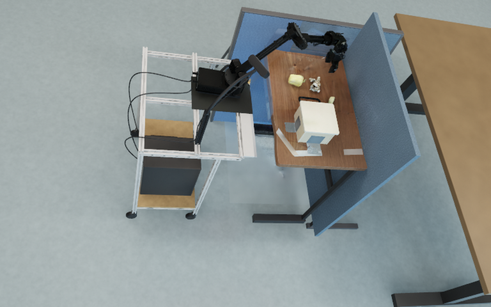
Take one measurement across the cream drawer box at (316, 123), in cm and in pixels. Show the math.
Physical span ≈ 14.8 cm
Endpoints: (315, 136), (318, 102)
Apparent span = sqrt((318 - 315)^2 + (136 - 102)^2) = 34 px
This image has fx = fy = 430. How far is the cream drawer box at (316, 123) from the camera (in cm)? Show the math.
Distance = focal length * physical span / apparent span = 430 * 14.8 / 34 = 187.2 cm
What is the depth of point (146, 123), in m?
2.290
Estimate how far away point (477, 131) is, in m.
2.104
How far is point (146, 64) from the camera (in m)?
1.786
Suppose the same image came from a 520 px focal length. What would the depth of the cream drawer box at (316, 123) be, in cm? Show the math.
Distance = focal length * physical span / apparent span = 520 * 14.8 / 34 = 226.4 cm
